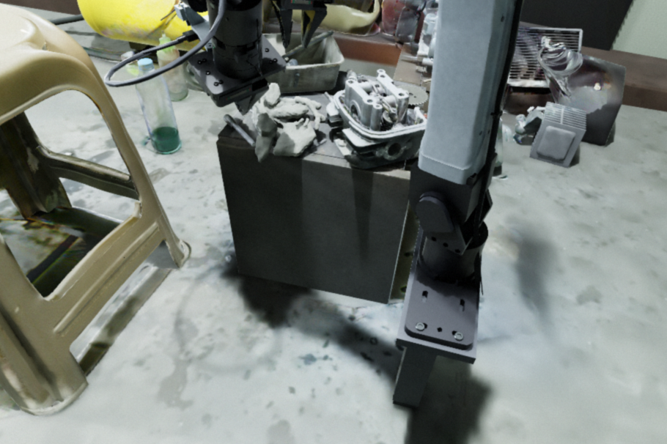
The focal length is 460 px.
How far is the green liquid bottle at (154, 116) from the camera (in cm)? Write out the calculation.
Actual span: about 6.7 cm
Opposite edges: (145, 119), (173, 111)
Apparent span = sqrt((173 - 145)^2 + (119 - 111)^2) = 29 px
Distance = focal length * actual span / apparent span = 460 * 6.7 / 29 = 106.3 cm
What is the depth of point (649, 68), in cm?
165.2
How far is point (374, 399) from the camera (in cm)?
74.4
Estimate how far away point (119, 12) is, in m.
1.344
